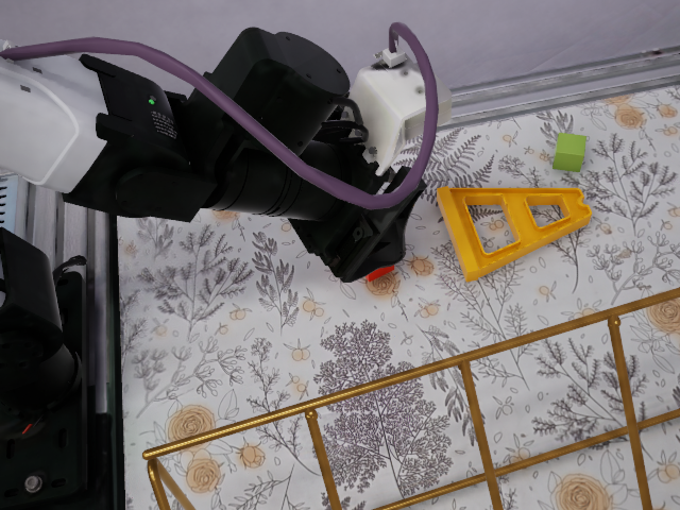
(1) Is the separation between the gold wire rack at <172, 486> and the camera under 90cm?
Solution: yes
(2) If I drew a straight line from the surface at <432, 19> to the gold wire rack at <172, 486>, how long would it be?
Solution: around 57.2cm
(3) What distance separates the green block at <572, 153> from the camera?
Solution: around 72.2cm
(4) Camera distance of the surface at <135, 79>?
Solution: around 46.7cm
